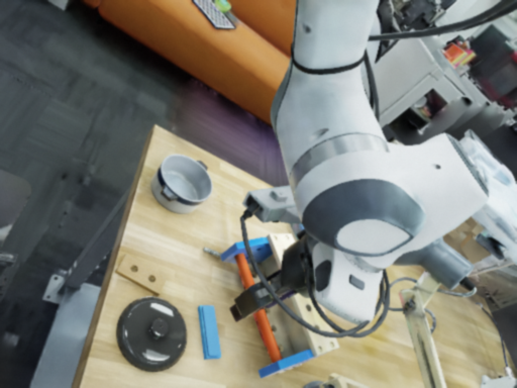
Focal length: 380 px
**Question:** how long the small wooden plate at (141, 282) in real life
A: 8.7 cm
B: 5.5 cm
**Answer:** A

**Question:** Determine whether the small wooden plate at (141, 282) is narrower than 7 cm.
A: No
B: Yes
**Answer:** B

**Question:** Could you tell me the width of the black pot lid at (162, 324)?
A: 5.5 cm
B: 1.2 cm
C: 2.6 cm
D: 11.8 cm
**Answer:** D

**Question:** Please compare the black pot lid at (162, 324) and the grey pot at (180, 179) and say which is nearer to the camera.
A: the grey pot
B: the black pot lid
**Answer:** B

**Question:** Find the distance between the small wooden plate at (141, 282) and the camera.
A: 21.5 cm
B: 67.3 cm
C: 12.1 cm
D: 38.0 cm
**Answer:** B

